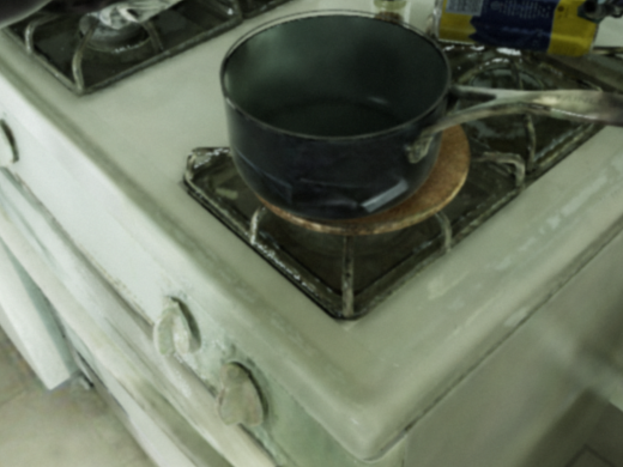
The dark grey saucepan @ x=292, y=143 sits 0.439 m from the camera.
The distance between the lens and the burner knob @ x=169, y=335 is 0.562 m.
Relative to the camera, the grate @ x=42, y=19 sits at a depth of 0.731 m.
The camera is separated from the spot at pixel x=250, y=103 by 0.559 m.
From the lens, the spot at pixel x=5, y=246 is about 1.127 m away.
